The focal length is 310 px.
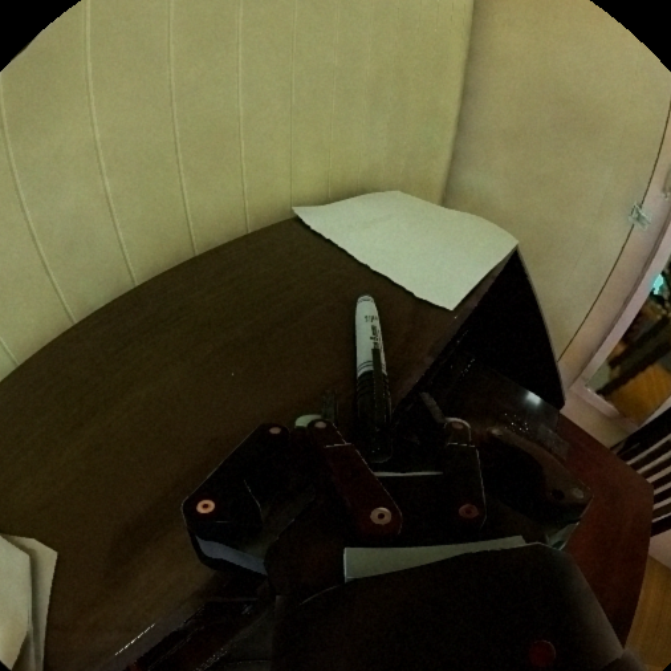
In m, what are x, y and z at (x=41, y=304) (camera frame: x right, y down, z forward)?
(-0.289, -0.041, 0.205)

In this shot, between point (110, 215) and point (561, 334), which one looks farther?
point (561, 334)

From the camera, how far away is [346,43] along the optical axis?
0.321m

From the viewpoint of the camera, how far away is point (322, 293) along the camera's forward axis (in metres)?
0.267

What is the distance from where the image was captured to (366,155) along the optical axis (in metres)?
0.505

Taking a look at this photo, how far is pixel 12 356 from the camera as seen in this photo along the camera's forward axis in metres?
0.189

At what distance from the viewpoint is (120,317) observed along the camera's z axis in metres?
0.234

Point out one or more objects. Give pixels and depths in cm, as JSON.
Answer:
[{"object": "chair", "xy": [655, 432], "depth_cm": 51.2}, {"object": "white paper sheet", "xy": [446, 268], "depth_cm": 31.2}]

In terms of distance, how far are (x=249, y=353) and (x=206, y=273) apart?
13.1 cm

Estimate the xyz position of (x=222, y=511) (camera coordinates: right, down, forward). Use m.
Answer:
(-0.031, 0.047, 0.070)

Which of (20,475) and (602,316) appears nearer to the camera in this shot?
(20,475)

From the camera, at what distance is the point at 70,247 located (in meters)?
0.213

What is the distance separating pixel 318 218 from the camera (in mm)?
397

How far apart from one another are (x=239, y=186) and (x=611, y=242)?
0.916 m

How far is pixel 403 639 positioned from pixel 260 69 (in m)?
0.447

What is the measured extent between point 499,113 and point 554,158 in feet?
0.640

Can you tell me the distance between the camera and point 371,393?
16.4cm

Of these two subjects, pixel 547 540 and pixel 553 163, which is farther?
pixel 553 163
